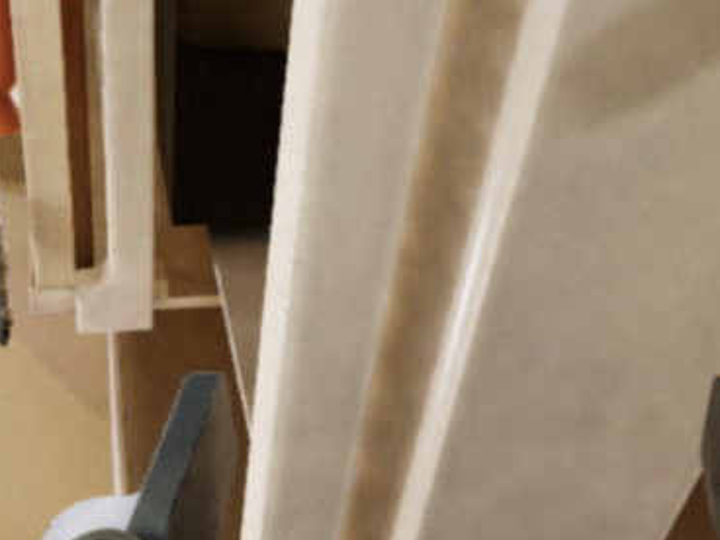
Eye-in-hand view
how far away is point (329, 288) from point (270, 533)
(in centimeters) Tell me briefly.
They're about 7.9 cm apart.
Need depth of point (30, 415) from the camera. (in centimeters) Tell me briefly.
Looks like 108.1 cm.
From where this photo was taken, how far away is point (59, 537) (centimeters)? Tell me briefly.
I'd say 13.2 cm.
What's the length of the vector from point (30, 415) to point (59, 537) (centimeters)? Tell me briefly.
About 101.6 cm apart.
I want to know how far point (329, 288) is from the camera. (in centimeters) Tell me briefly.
Its depth is about 18.4 cm.
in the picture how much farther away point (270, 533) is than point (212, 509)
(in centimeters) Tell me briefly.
Point (270, 533) is farther by 8.0 cm.
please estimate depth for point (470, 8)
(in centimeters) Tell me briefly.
Depth: 16.2 cm.
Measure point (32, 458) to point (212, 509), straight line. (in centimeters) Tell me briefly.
I'd say 106.4 cm.
